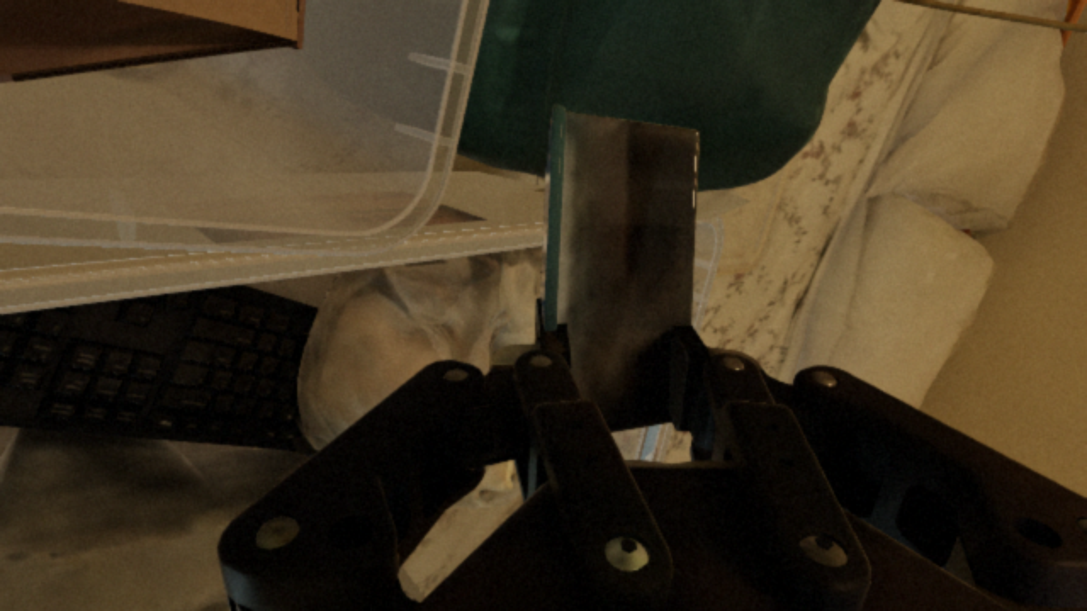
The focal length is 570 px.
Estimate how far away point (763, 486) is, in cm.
8.3
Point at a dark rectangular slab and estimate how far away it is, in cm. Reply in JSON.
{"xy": [636, 167], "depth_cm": 14.4}
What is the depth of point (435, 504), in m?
0.114
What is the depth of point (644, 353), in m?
0.148
